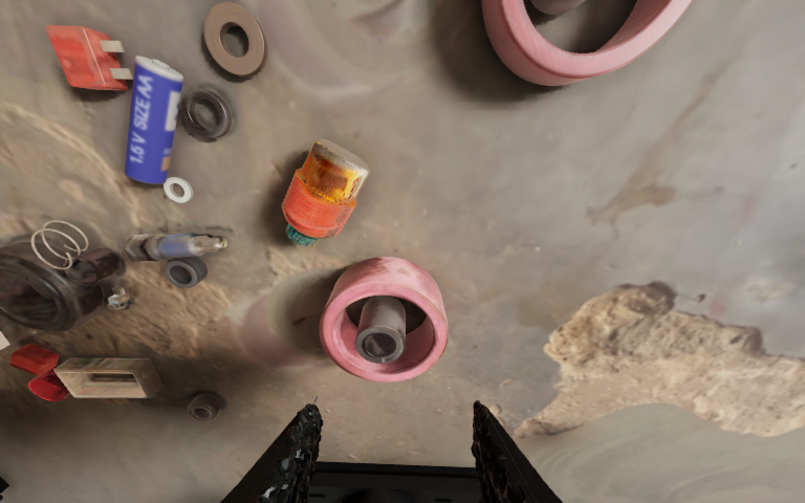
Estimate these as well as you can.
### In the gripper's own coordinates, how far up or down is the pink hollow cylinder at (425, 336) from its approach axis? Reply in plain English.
The up/down move of the end effector in its own frame that lines it up with the pink hollow cylinder at (425, 336) is 1.8 centimeters down.

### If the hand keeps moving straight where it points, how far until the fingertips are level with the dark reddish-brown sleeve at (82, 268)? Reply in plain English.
The dark reddish-brown sleeve at (82, 268) lies ahead of the gripper tips, along the gripper axis, by 7.0 centimeters.

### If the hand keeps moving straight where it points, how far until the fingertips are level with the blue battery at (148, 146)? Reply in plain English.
The blue battery at (148, 146) lies ahead of the gripper tips, along the gripper axis, by 6.2 centimeters.

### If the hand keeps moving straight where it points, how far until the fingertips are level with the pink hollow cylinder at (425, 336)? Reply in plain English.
The pink hollow cylinder at (425, 336) lies ahead of the gripper tips, along the gripper axis, by 6.1 centimeters.

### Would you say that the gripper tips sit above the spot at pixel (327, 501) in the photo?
Yes.

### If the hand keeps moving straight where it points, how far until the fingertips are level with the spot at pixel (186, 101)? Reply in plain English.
The spot at pixel (186, 101) lies ahead of the gripper tips, along the gripper axis, by 7.1 centimeters.

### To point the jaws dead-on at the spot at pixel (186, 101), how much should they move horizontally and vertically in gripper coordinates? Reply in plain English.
To line the gripper up with the spot at pixel (186, 101) in its own frame, it should move 9.4 centimeters left and 10.8 centimeters up.

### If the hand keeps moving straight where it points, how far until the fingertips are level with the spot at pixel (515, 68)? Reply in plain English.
The spot at pixel (515, 68) lies ahead of the gripper tips, along the gripper axis, by 6.9 centimeters.

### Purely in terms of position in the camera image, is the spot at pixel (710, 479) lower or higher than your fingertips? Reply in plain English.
In the camera image, the spot at pixel (710, 479) appears lower than the fingertips.

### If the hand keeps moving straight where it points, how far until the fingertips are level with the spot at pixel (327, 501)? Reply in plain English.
The spot at pixel (327, 501) lies ahead of the gripper tips, along the gripper axis, by 5.8 centimeters.

